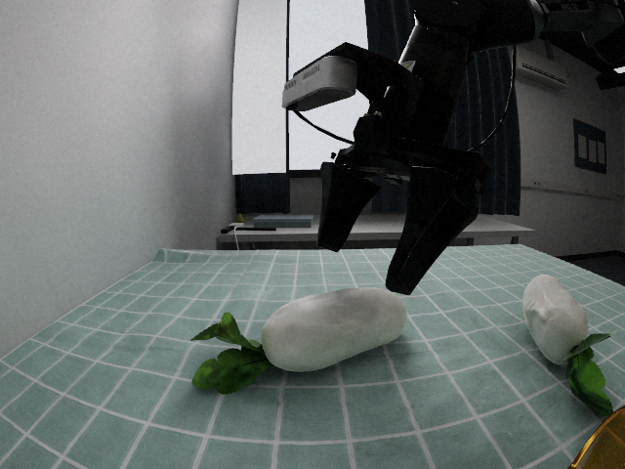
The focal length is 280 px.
Operator: Identify whichever of the grey flat box at pixel (x=305, y=223) and the white radish at pixel (x=304, y=323) lies farther from the camera. Answer in a sentence.
Robot: The grey flat box is farther.
Operator: I'd like to know the distance between point (x=39, y=179) and point (x=275, y=333). Answer in centimeters. Answer in a sentence.
Robot: It comes to 30.6 cm.
Operator: What's the distance between the grey flat box at pixel (x=305, y=223) and the white radish at pixel (x=304, y=323)? Answer in centimeters. Tell me briefly.
Robot: Looks like 77.6 cm.
Operator: How far does point (x=559, y=268) lie from the point of view of this shot? Answer in centimeters. Tell me briefly.
Robot: Approximately 35.5 cm.
Operator: Where along the depth axis is point (x=1, y=211), counting from the camera? Answer in centimeters. Tell me briefly.
Robot: Depth: 14.5 cm.
Operator: i need the depth for point (x=152, y=188)
Answer in centimeters. Answer in a sentence.
Robot: The depth is 46.4 cm.
